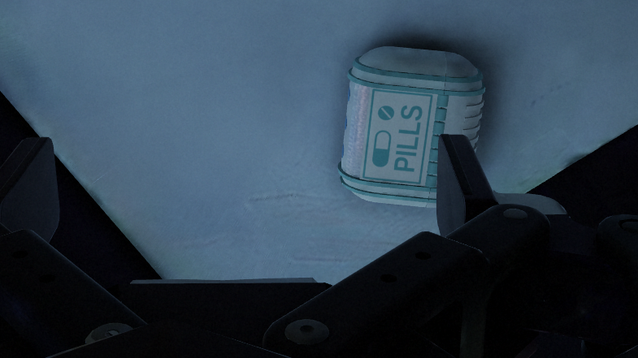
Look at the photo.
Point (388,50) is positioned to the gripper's right.
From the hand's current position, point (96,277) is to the left.
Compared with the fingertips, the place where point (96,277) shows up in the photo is lower.
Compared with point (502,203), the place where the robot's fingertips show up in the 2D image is higher.
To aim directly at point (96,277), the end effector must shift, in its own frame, down.
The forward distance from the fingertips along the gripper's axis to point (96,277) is 0.09 m.
